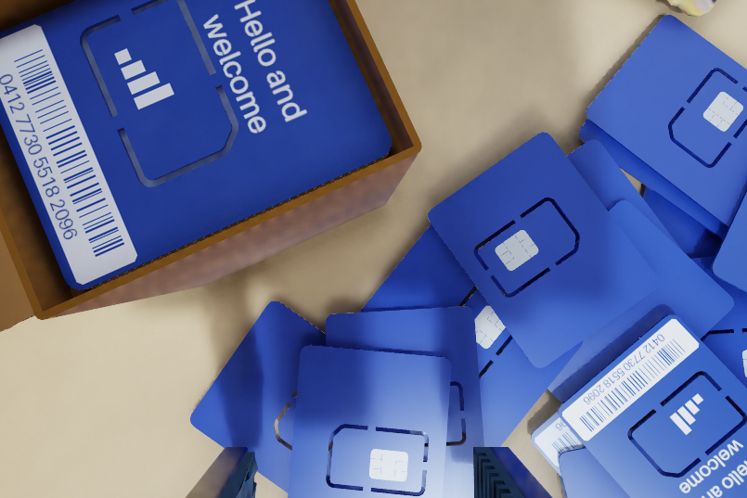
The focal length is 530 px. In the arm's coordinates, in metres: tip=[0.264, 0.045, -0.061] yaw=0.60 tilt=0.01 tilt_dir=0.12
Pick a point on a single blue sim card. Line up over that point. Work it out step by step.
Single blue sim card: pixel (345, 373)
Going straight down, the gripper lands at: (364, 465)
Error right in the image ≈ -0.006 m
Error up in the image ≈ 0.026 m
Image right, in the arm's axes = (cos(yaw), sin(yaw)) = (cos(0.60), sin(0.60)) = (0.825, 0.565)
Image up, in the arm's axes = (-sin(yaw), cos(yaw)) = (-0.565, 0.825)
Move = error right × image right + error up × image up = -0.006 × (0.825, 0.565) + 0.026 × (-0.565, 0.825) = (-0.020, 0.018) m
New position = tip + move = (0.264, 0.045) + (-0.020, 0.018) = (0.244, 0.063) m
Length of the move = √((-0.020)² + 0.018²) = 0.027 m
Lined up before the move (within 0.02 m)? 0.027 ≥ 0.02, so no
